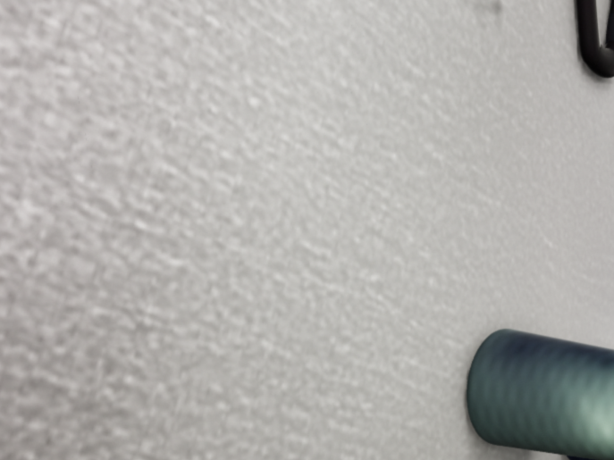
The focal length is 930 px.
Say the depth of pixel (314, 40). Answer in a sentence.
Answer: In this image, the depth of pixel (314, 40) is roughly 349mm.
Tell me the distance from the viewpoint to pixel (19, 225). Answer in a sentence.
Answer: In this image, the depth of pixel (19, 225) is roughly 268mm.
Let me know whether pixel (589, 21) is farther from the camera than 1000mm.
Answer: No
